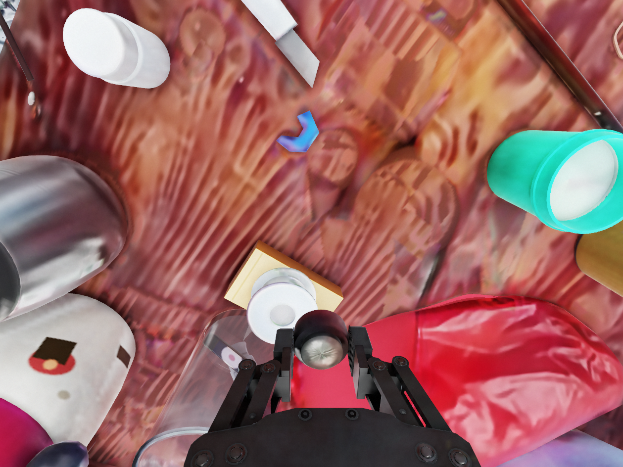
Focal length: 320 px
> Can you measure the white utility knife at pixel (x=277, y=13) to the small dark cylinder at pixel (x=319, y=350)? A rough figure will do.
about 21 centimeters
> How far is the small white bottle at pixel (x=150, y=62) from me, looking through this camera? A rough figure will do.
about 20 centimeters
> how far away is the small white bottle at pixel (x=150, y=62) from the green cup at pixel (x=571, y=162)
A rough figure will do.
about 27 centimeters
